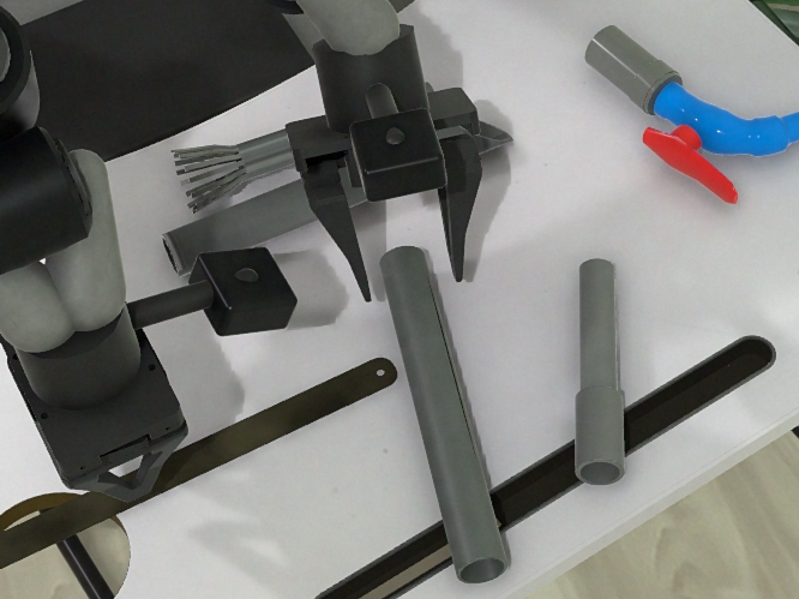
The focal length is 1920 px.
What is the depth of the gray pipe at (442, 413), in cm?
107.5
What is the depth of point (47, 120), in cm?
130.3
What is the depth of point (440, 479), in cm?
102.6
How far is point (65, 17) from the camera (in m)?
1.360
